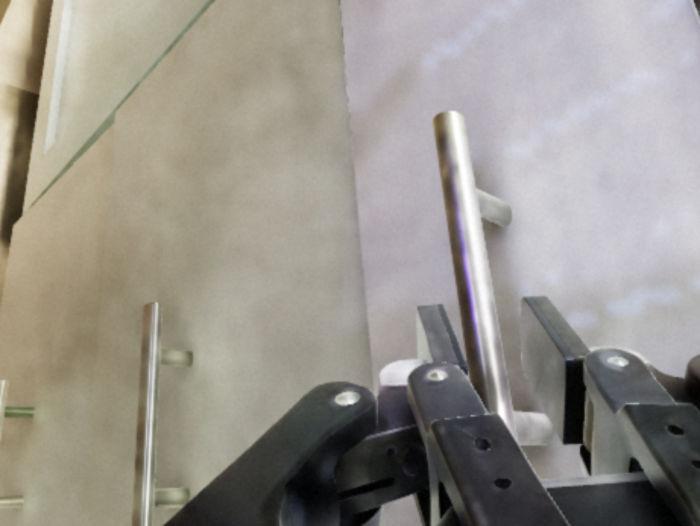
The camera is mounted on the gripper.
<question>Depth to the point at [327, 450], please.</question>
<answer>Approx. 10.7 centimetres</answer>
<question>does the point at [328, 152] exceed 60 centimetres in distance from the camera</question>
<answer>Nope</answer>
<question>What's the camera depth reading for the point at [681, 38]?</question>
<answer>Approx. 18.5 centimetres</answer>
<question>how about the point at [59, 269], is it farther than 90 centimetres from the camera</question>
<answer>Nope</answer>
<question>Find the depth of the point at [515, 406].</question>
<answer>Approx. 20.6 centimetres</answer>
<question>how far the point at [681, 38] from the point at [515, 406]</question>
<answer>Approx. 12.7 centimetres</answer>
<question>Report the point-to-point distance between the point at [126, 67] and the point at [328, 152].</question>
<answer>Approx. 36.4 centimetres</answer>
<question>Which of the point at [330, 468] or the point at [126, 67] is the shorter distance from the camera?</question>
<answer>The point at [330, 468]</answer>
